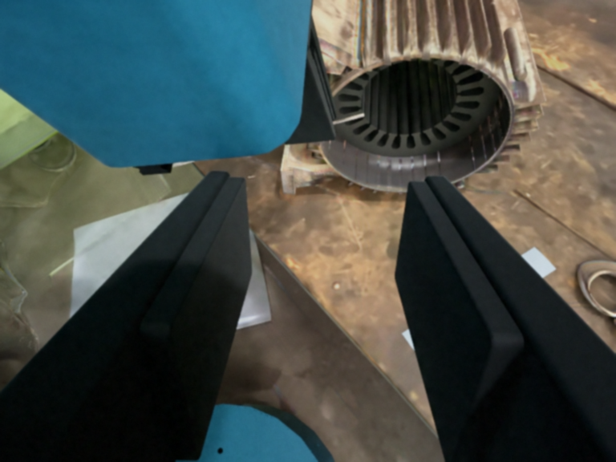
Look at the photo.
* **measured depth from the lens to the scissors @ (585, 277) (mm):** 296
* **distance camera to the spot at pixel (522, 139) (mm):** 271
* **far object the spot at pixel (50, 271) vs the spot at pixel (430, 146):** spot at pixel (50, 271)
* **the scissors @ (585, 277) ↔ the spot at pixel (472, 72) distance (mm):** 181
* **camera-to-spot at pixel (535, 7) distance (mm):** 433
